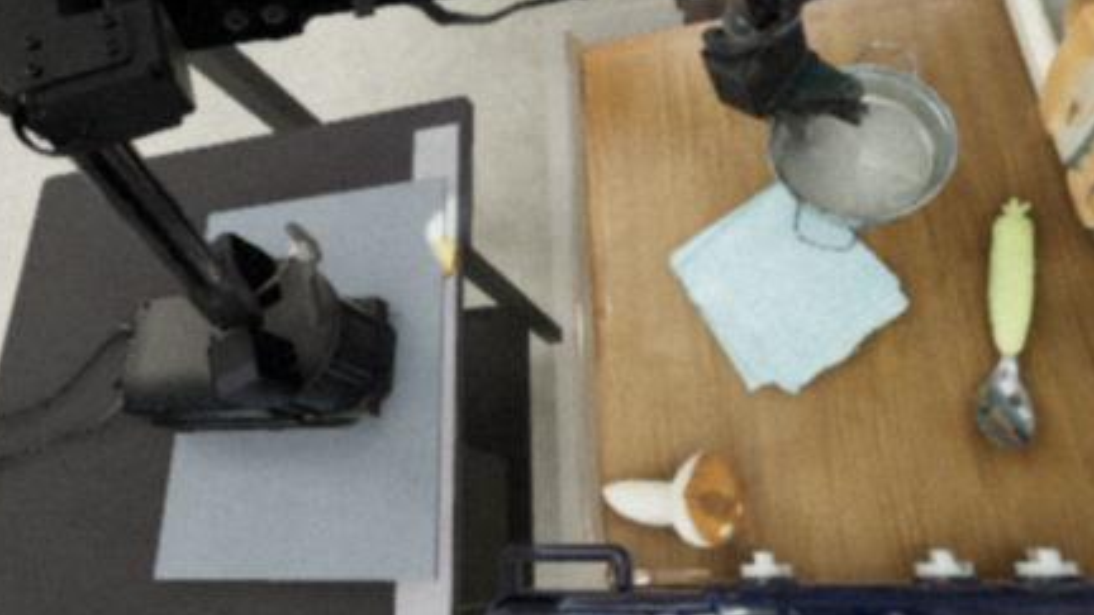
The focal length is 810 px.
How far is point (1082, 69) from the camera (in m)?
0.433
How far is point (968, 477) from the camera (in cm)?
46.6
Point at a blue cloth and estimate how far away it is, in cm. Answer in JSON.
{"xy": [735, 282], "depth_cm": 55.0}
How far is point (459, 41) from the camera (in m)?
1.604
